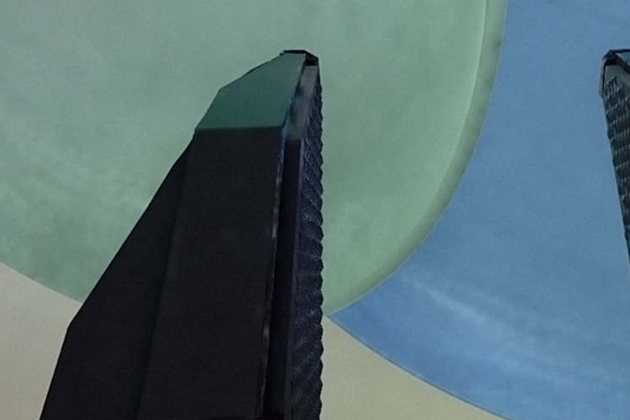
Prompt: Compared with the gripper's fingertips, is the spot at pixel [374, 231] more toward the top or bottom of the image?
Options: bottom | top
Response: bottom

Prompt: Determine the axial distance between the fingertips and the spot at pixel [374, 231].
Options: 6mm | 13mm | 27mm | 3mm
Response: 27mm

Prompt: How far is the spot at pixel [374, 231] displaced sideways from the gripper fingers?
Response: 10mm to the left

